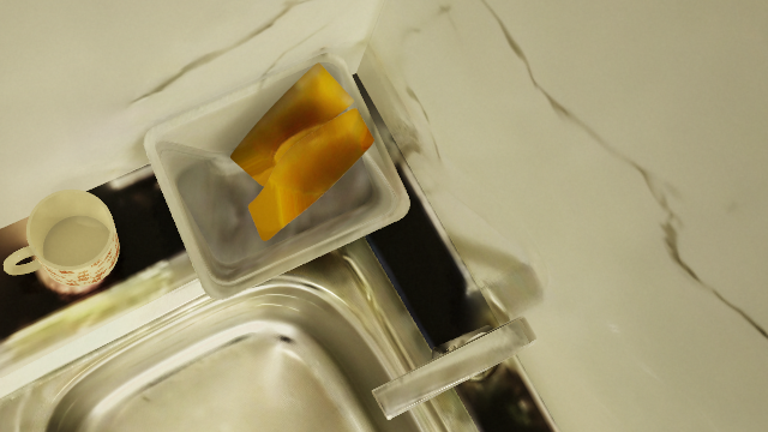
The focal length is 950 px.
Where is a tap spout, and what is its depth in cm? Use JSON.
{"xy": [441, 371], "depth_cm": 77.3}
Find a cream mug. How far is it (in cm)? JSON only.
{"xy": [71, 240], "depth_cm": 97.6}
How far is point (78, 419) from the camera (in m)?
1.043
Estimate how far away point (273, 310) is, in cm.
110.8
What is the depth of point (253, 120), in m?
1.005
